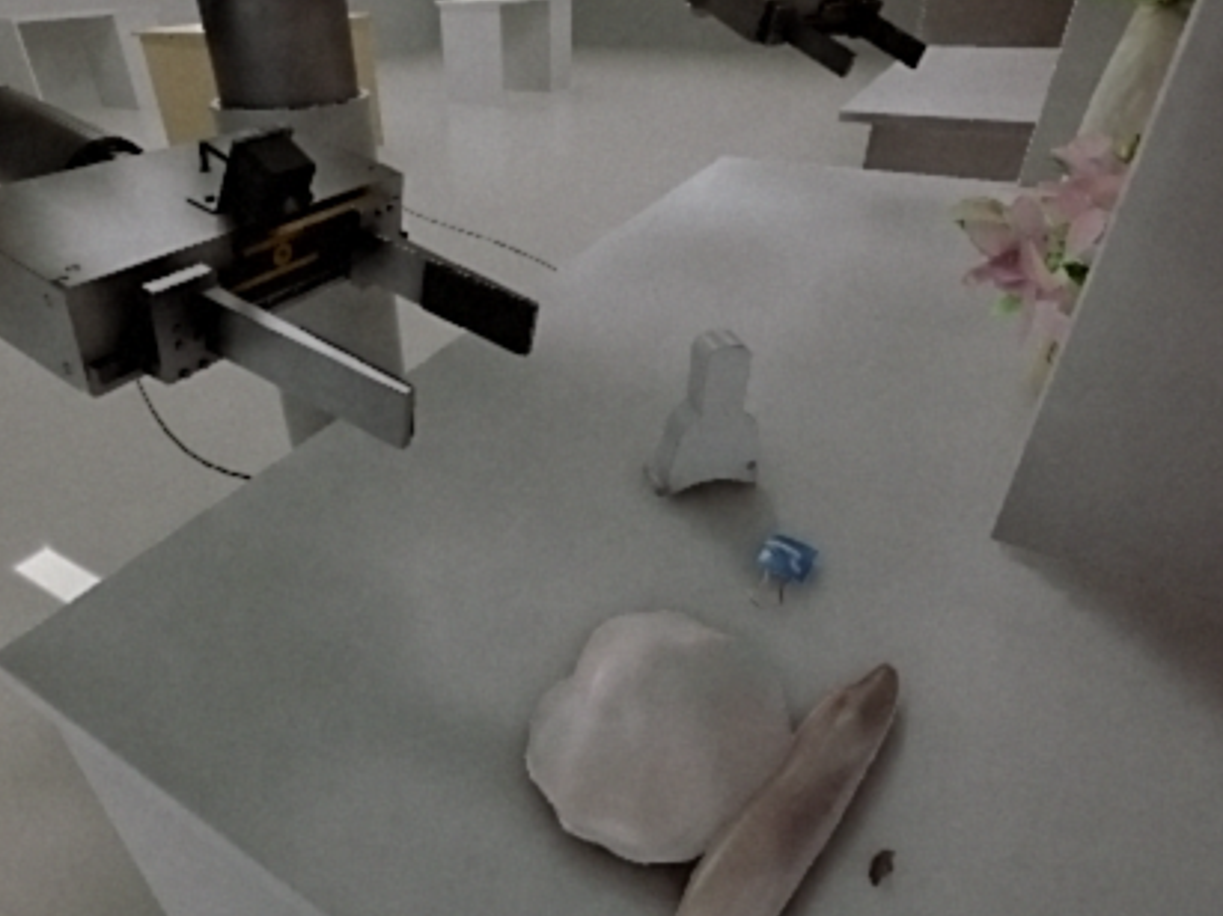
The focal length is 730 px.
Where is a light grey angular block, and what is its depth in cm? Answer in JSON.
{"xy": [700, 438], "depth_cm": 37.8}
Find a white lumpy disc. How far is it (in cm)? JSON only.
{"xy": [647, 780], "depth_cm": 24.4}
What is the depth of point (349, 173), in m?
0.333
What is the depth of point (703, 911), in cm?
21.0
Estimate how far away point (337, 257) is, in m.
0.329
